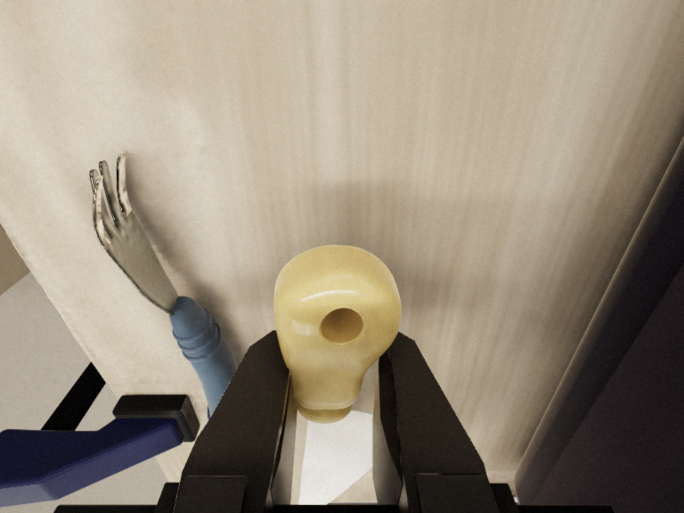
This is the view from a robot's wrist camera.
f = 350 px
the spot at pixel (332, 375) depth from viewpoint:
81 millimeters
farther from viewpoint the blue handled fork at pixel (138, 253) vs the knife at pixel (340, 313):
The blue handled fork
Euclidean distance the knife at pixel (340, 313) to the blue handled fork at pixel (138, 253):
69 millimeters
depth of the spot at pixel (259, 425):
68 millimeters
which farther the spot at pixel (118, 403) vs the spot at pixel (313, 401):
The spot at pixel (118, 403)
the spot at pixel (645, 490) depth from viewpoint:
96 millimeters
